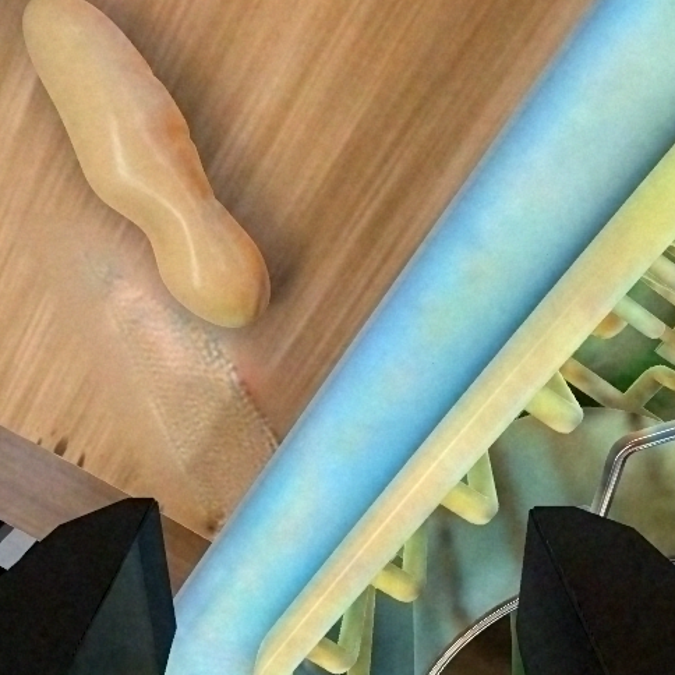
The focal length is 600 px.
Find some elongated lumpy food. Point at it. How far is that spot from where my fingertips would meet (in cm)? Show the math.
Where the fingertips would meet: pixel (345, 564), depth ≈ 7.8 cm
Elongated lumpy food: pixel (84, 52), depth ≈ 14.9 cm
Ahead = object depth - fingertip depth = 14.9 - 7.8 = 7.1 cm
Right of the fingertips ≈ -6.7 cm
Down from the fingertips ≈ -10.0 cm
Total distance = √(ahead² + right² + down²) = √(7.1² + (-6.7)² + (-10.0)²) = 14.0 cm
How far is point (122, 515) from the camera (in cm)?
7.0
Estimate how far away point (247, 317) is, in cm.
17.8
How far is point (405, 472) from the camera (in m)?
0.12
